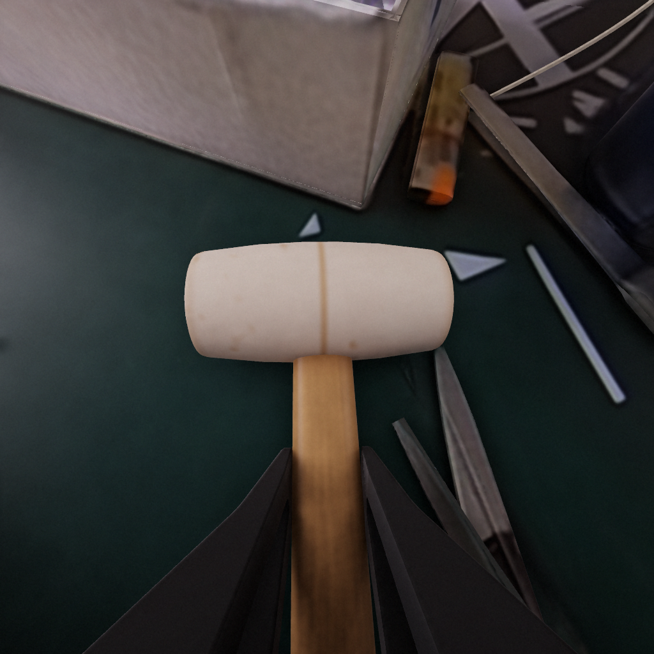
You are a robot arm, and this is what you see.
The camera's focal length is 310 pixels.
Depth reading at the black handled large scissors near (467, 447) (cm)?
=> 12.5 cm.
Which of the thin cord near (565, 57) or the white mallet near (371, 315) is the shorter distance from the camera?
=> The white mallet.
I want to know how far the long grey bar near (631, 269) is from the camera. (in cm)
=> 13.8 cm.
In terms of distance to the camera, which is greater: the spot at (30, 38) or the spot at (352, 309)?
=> The spot at (30, 38).
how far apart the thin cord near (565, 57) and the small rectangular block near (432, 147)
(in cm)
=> 8.7 cm.
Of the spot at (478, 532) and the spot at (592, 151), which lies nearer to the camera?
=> The spot at (478, 532).
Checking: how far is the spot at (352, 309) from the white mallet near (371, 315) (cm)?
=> 0.6 cm.
